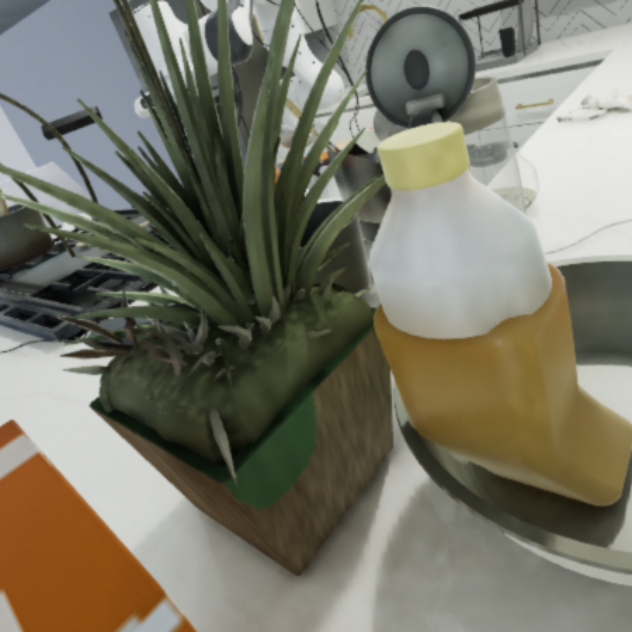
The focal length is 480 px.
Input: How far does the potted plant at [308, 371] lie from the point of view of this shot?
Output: 31.0 centimetres.
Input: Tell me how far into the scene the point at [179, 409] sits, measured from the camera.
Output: 28.8 centimetres.
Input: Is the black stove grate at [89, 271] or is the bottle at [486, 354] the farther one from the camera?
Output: The black stove grate.
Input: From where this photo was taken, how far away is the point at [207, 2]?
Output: 104.1 centimetres.
